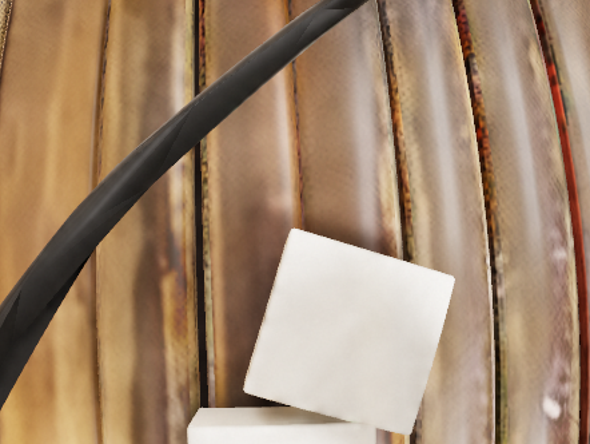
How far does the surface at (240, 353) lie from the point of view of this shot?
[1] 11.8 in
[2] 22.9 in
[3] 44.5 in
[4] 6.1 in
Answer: [4] 6.1 in
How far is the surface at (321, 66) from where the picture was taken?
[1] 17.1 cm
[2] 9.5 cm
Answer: [1] 17.1 cm
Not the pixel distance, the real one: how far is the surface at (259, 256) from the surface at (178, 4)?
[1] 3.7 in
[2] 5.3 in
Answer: [1] 3.7 in
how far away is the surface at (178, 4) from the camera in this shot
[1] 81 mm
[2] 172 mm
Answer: [2] 172 mm
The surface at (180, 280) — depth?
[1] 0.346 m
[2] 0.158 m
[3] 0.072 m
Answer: [2] 0.158 m
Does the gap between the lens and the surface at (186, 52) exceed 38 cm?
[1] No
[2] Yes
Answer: [1] No
